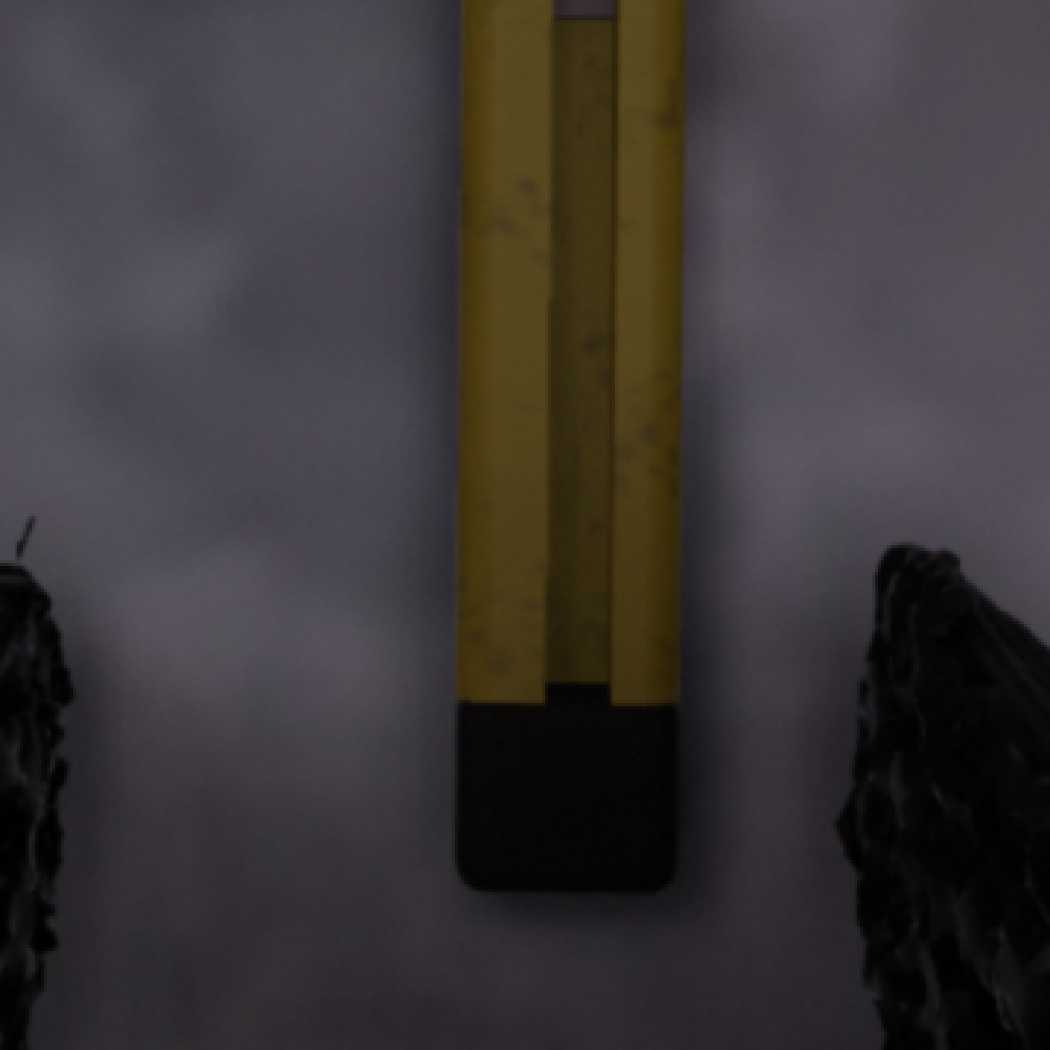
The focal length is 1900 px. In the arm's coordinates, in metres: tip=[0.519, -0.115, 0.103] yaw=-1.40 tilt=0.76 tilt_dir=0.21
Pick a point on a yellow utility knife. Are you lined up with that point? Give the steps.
Yellow utility knife: at (596, 383)
Going straight down, the gripper lands at: (447, 621)
Error right in the image ≈ 0.010 m
Error up in the image ≈ 0.016 m
Image right, in the arm's axes = (cos(yaw), sin(yaw)) = (cos(-1.40), sin(-1.40)) = (0.170, -0.985)
Image up, in the arm's axes = (-sin(yaw), cos(yaw)) = (0.985, 0.170)
Move = error right * image right + error up * image up = 0.010 * (0.170, -0.985) + 0.016 * (0.985, 0.170) = (0.017, -0.007) m
Target = tip + move = (0.519, -0.115) + (0.017, -0.007) = (0.536, -0.122) m
Distance to move = sqrt(0.017^2 + (-0.007)^2) = 0.018 m
Lined up (within 0.02 m)? 0.018 < 0.02, so yes
